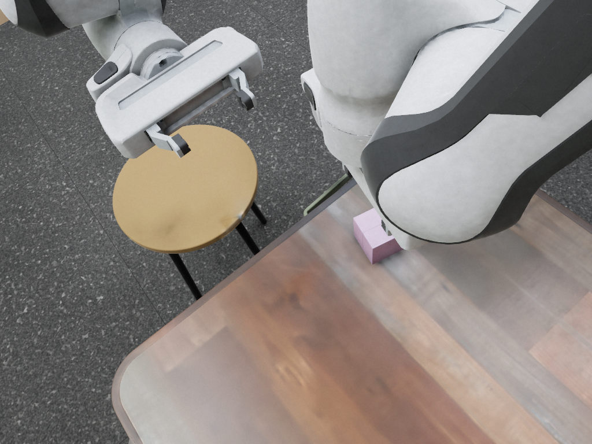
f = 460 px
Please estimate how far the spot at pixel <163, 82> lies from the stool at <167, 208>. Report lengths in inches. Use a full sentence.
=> The stool at <167, 208> lies at a distance from the spot at pixel <163, 82> of about 19.2 inches.
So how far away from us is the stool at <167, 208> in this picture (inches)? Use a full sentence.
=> The stool at <167, 208> sits 38.9 inches from the camera.
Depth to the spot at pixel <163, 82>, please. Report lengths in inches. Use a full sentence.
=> Measured from the camera, the spot at pixel <163, 82> is 21.0 inches away.
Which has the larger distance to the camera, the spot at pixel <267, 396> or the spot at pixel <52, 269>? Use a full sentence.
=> Depth comparison of the spot at pixel <267, 396> and the spot at pixel <52, 269>: the farther is the spot at pixel <52, 269>.
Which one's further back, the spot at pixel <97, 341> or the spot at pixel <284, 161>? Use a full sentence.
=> For the spot at pixel <97, 341> versus the spot at pixel <284, 161>, the deeper object is the spot at pixel <284, 161>.
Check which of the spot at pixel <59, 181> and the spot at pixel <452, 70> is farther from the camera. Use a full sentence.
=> Of the spot at pixel <59, 181> and the spot at pixel <452, 70>, the more distant from the viewpoint is the spot at pixel <59, 181>.
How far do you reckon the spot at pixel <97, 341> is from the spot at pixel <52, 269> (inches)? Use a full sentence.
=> The straight-line distance between the spot at pixel <97, 341> and the spot at pixel <52, 269> is 12.5 inches.
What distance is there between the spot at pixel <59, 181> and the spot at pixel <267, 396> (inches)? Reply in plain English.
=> Straight-line distance, the spot at pixel <59, 181> to the spot at pixel <267, 396>: 56.3 inches.
